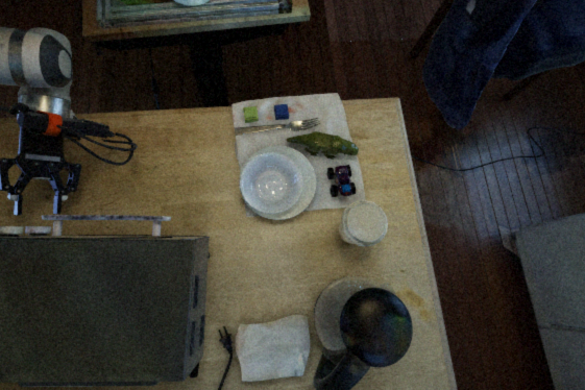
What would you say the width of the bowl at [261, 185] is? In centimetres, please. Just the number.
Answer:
13.8
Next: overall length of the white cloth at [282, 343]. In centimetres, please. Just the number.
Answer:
14.7
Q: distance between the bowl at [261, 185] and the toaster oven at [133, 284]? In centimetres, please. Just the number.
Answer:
34.6
